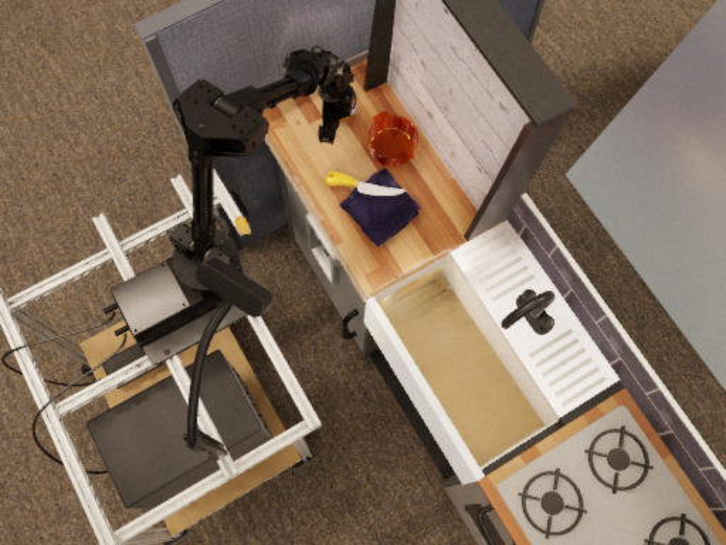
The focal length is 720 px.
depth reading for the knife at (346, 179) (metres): 1.23
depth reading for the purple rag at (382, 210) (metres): 1.22
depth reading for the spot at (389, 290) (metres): 1.22
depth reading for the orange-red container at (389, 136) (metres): 1.27
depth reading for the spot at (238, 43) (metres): 1.15
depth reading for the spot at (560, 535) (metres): 1.07
